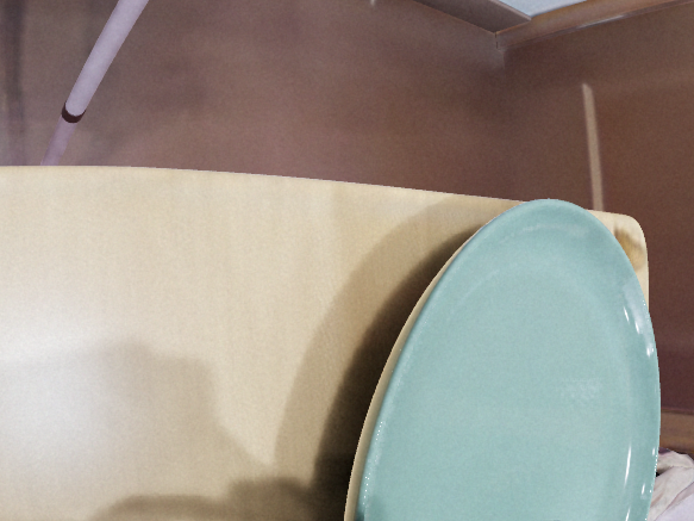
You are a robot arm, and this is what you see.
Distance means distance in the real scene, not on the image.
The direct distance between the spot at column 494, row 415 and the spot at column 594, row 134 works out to 1205 millimetres.
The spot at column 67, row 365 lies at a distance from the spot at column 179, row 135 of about 800 millimetres.
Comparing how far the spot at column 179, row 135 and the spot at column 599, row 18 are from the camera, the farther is the spot at column 599, row 18.
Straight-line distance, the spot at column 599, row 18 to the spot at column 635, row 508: 1213 millimetres.
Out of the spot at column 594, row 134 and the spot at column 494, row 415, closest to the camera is the spot at column 494, row 415.
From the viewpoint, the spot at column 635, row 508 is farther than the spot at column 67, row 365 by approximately 121 millimetres.
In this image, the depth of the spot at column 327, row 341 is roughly 144 millimetres.
